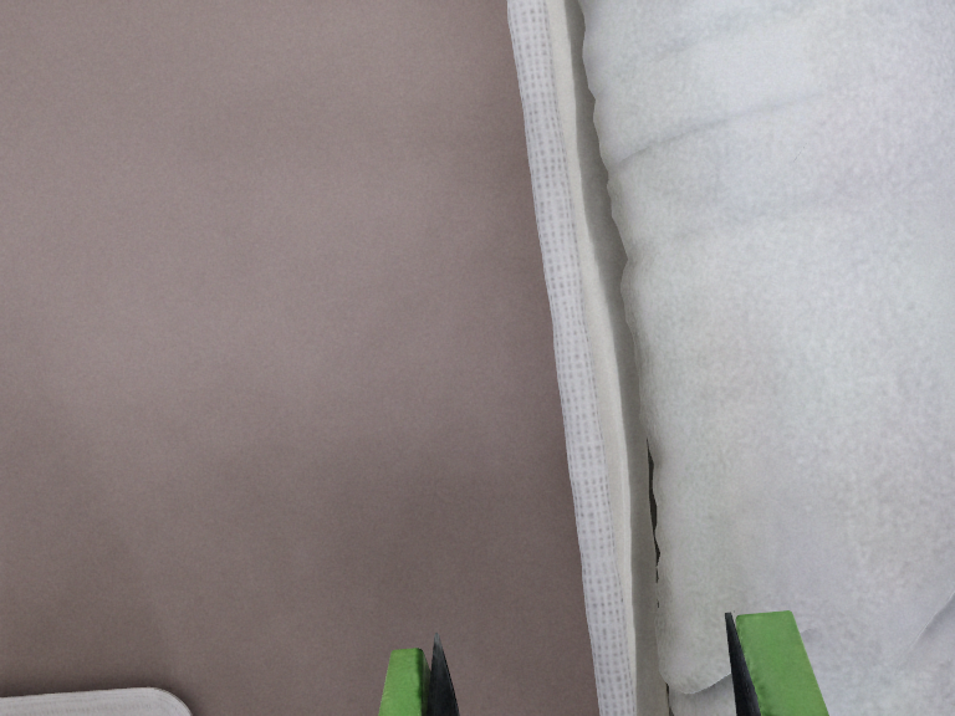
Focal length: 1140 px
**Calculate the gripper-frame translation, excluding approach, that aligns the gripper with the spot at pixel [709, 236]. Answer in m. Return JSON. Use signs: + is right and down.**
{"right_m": 0.028, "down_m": -0.036}

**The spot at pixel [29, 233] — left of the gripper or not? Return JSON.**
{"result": true}

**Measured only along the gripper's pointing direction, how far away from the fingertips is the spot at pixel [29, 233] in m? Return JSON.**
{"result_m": 0.196}

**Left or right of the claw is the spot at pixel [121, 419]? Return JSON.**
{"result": "left"}

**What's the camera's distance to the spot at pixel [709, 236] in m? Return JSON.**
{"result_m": 0.240}

